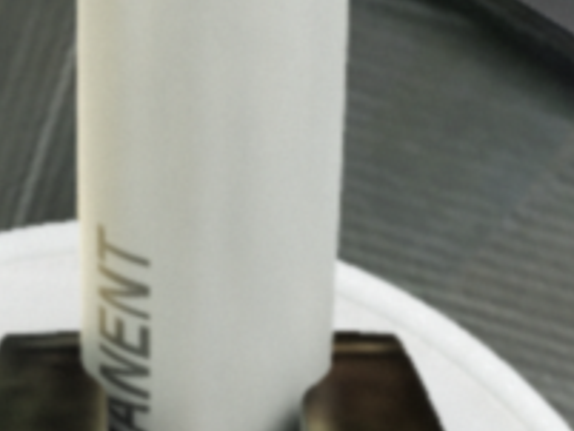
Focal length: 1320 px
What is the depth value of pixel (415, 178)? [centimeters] approximately 98.1 cm
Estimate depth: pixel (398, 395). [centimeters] approximately 7.8 cm
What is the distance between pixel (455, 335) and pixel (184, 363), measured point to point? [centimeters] approximately 7.1 cm
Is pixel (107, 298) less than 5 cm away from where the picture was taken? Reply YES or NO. NO
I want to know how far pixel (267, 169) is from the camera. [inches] approximately 2.7 in
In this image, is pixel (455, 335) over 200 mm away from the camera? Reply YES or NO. NO
